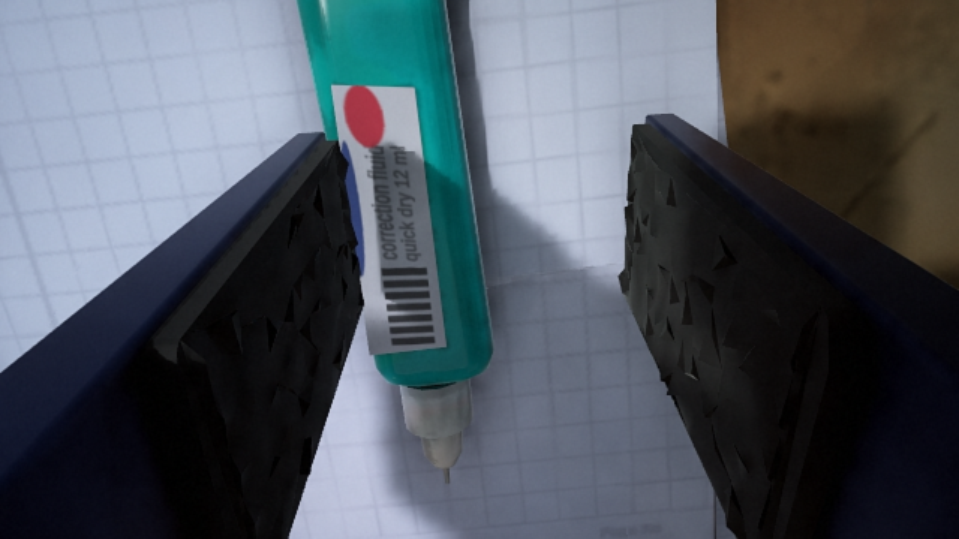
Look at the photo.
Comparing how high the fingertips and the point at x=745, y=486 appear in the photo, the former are higher.
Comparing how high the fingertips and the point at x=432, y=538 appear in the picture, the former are higher.
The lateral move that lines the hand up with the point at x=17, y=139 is 3 inches left.
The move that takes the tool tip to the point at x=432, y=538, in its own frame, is 0 inches left, 3 inches down and 1 inch forward.
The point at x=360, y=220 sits 1 inch from the gripper's fingertips.
